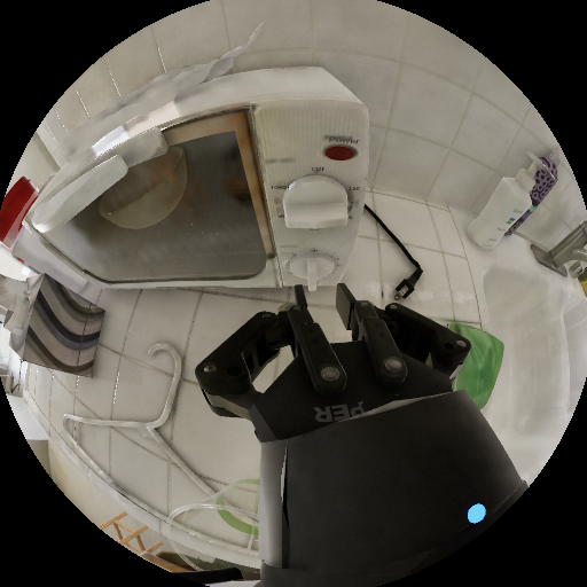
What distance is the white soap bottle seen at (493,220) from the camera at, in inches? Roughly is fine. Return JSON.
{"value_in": 8}

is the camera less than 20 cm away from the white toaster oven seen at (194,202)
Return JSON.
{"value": true}

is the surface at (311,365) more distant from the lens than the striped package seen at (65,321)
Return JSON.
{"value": false}

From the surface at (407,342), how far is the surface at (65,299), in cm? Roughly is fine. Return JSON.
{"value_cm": 38}

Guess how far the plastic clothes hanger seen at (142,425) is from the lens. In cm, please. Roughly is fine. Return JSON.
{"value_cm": 17}

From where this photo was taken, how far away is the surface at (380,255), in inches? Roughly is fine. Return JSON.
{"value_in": 11}

